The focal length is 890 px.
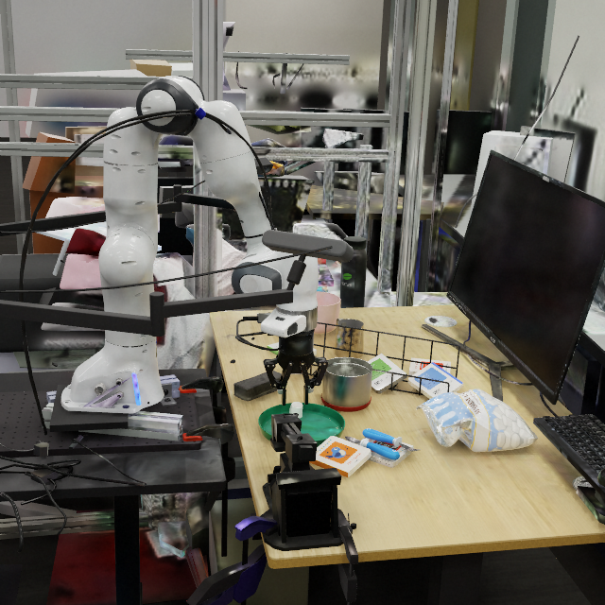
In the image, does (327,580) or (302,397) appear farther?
(327,580)

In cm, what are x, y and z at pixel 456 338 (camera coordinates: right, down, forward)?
(42.3, 10.0, 244.7)

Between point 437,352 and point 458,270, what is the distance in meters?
0.293

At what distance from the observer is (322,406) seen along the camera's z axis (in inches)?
77.22

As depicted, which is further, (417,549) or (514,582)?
(514,582)

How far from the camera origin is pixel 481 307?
7.647 ft

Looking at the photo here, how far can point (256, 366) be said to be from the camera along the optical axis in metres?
2.218

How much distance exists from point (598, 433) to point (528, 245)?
0.541 m

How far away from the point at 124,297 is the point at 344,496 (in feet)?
2.001

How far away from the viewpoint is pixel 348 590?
1.467 metres

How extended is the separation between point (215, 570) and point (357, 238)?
3.502 ft

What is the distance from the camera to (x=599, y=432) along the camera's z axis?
69.93 inches

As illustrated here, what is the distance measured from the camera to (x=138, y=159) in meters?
1.779

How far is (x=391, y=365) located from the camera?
7.008ft

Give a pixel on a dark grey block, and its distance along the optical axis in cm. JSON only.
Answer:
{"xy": [261, 388], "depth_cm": 204.2}

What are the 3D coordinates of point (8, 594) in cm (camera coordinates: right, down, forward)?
(-83.5, 82.7, 252.2)

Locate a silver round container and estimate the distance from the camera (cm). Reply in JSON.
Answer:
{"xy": [351, 393], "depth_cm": 196.9}

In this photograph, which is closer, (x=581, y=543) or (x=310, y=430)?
(x=581, y=543)

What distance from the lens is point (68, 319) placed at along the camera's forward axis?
4.946 feet

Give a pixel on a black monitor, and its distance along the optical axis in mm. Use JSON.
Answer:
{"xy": [551, 275], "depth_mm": 2003}
